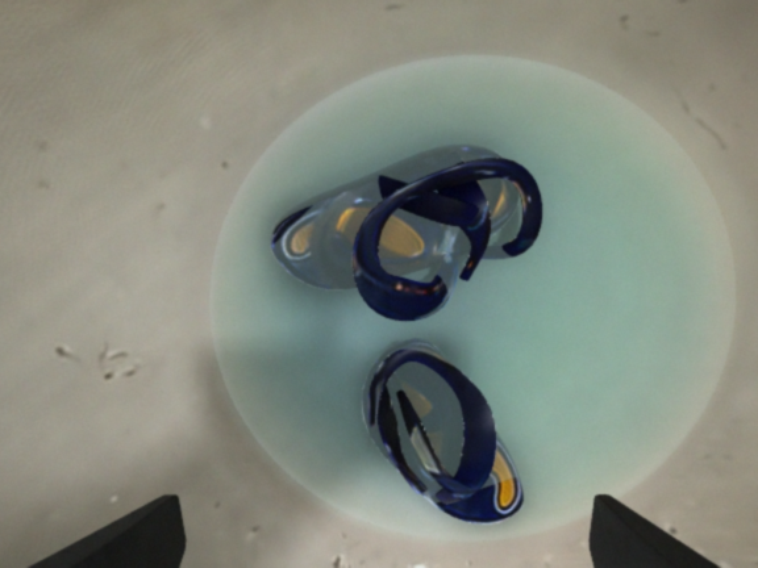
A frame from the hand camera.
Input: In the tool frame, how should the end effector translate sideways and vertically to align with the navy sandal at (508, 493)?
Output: 6.4 cm to the right; 14.3 cm down
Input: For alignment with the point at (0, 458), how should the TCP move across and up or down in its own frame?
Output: 16.7 cm to the left; 5.2 cm down
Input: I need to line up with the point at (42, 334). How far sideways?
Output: 15.5 cm to the left
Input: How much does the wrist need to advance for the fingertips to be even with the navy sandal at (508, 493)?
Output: About 17.6 cm
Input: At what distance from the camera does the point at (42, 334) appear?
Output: About 22.0 cm
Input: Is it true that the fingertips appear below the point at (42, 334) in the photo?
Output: Yes
